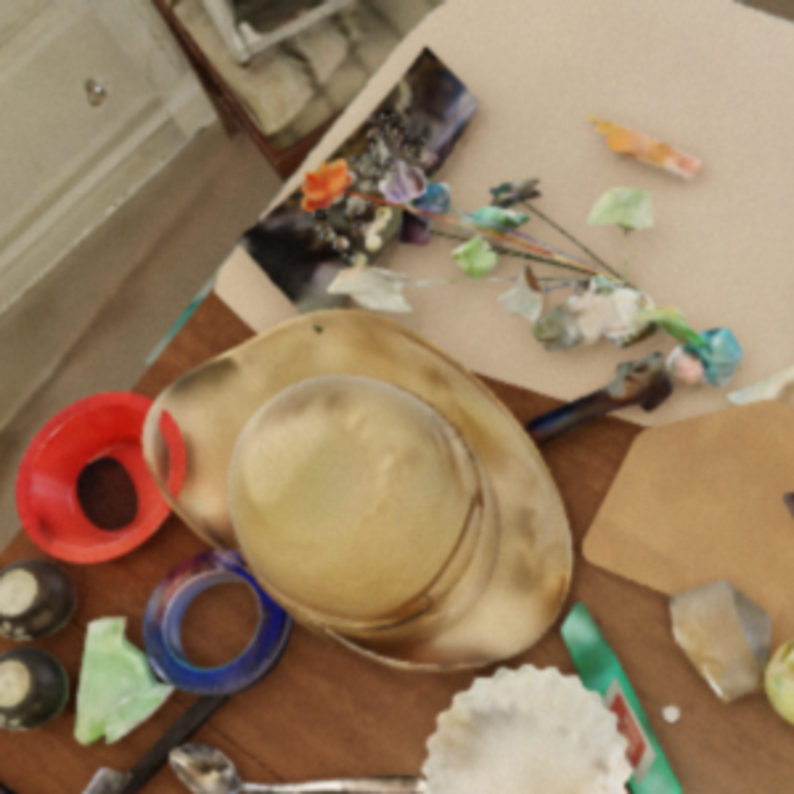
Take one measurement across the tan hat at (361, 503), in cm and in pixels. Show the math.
Actual size ≈ 22.8 cm
Opposite edges: (275, 603), (473, 374)
Apparent size = √((473 − 275)² + (603 − 374)²) = 303 px
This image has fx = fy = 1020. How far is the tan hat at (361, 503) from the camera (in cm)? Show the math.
Depth = focal length × actual size / apparent size = 1020 × 22.8 / 303 = 76.8 cm
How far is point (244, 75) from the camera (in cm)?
146.1
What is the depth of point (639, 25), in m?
0.94
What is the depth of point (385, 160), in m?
0.92
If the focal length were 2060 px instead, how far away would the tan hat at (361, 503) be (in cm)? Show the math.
Depth = focal length × actual size / apparent size = 2060 × 22.8 / 303 = 155.0 cm
